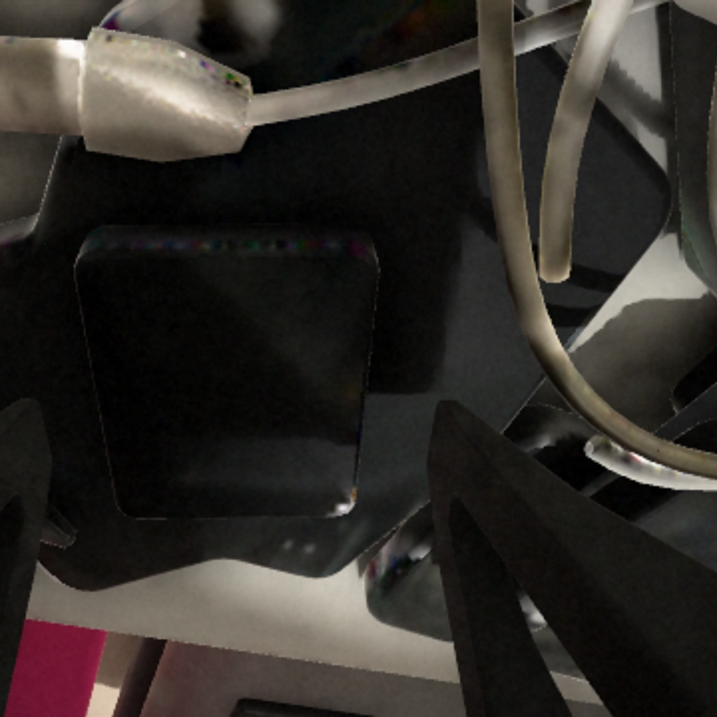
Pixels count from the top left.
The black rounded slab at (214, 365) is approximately 42 millimetres in width.
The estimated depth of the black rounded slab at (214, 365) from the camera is 113 millimetres.
